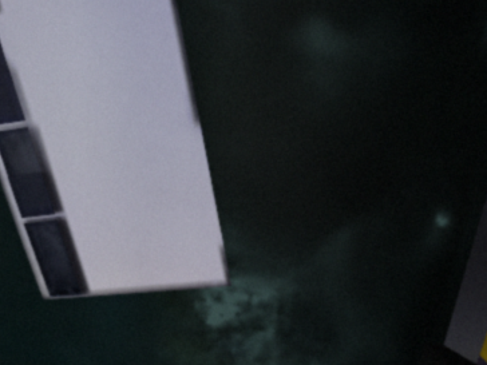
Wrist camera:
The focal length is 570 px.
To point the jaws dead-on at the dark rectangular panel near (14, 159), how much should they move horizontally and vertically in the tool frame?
left 0.079 meters, then down 0.015 meters
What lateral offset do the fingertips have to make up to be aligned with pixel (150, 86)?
left 0.018 meters
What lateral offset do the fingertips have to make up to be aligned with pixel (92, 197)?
left 0.045 meters
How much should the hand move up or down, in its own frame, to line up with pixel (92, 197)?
down 0.030 meters
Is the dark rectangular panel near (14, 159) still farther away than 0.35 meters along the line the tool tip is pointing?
no
